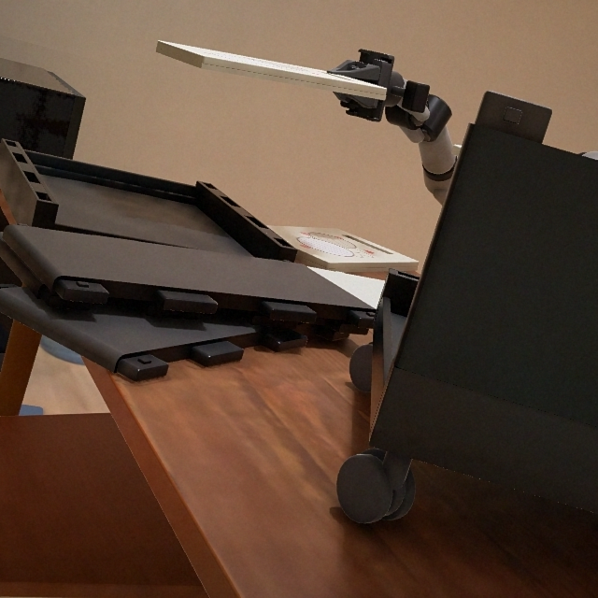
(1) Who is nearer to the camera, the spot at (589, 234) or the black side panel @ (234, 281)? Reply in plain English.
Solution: The spot at (589, 234) is closest.
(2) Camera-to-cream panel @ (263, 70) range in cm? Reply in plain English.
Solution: Close to 123 cm.
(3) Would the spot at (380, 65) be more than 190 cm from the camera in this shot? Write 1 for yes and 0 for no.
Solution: 0
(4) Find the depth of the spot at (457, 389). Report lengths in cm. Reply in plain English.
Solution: 60 cm, roughly.
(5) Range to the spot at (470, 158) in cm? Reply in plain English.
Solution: About 58 cm.
